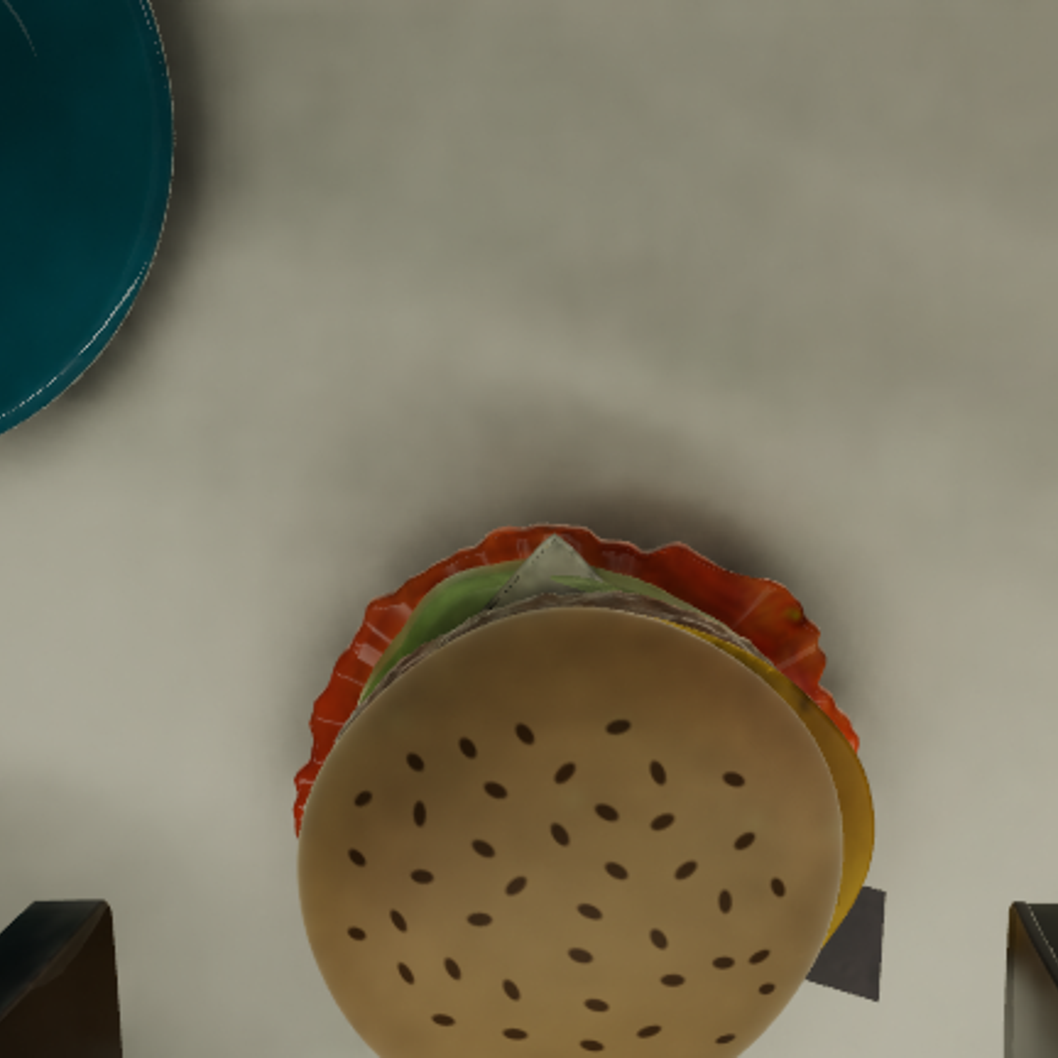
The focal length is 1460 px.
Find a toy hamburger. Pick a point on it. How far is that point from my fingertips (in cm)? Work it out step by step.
Where the fingertips would meet: at (571, 934), depth ≈ 15.5 cm
Toy hamburger: at (652, 860), depth ≈ 16.6 cm
Forward = object depth − fingertip depth = 16.6 − 15.5 = 1.1 cm
Right of the fingertips ≈ 0.8 cm
Down from the fingertips ≈ -0.5 cm
Straight-line distance = √(forward² + right² + down²) = √(1.1² + 0.8² + (-0.5)²) = 1.4 cm
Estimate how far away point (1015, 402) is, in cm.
22.1
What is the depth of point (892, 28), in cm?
21.1
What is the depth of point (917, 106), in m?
0.213
